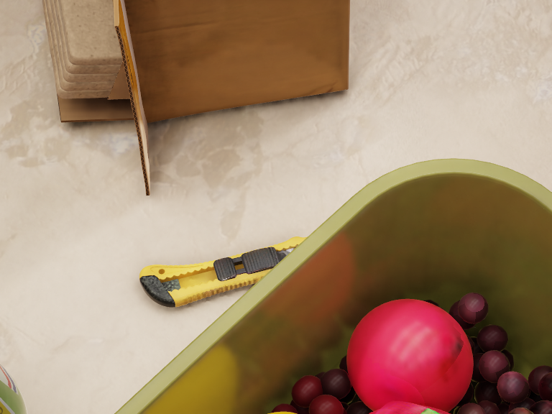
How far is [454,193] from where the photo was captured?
3.483ft

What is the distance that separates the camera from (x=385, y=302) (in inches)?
43.61

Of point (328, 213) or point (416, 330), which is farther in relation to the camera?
point (328, 213)

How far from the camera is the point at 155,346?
1176 mm

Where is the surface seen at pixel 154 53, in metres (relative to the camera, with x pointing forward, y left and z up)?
(1.168, 0.074, 0.093)

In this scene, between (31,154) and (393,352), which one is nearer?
(393,352)

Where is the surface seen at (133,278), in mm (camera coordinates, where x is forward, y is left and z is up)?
(1196, 89, -45)

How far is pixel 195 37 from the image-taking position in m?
1.161

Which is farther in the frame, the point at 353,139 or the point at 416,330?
the point at 353,139

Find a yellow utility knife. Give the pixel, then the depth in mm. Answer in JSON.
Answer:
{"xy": [249, 264], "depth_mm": 1188}

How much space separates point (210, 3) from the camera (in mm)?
1129

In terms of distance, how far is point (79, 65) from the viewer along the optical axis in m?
1.173

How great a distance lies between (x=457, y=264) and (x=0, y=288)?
285 millimetres

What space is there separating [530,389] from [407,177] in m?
0.175

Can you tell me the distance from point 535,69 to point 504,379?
262 millimetres

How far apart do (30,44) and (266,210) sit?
198 millimetres

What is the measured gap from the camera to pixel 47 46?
1.270 m

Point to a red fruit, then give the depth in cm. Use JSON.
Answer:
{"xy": [385, 344], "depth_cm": 107.9}

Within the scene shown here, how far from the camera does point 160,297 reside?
1179 millimetres
